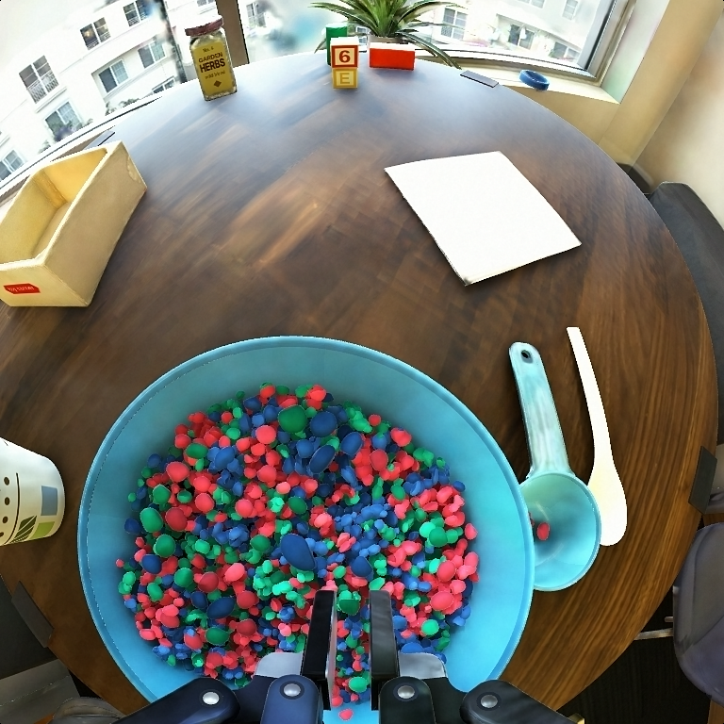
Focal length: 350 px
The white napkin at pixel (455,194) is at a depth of 252 mm.
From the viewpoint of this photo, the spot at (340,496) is 137 mm away.
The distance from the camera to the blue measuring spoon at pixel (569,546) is 152 mm.
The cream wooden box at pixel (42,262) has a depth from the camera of 159 mm.
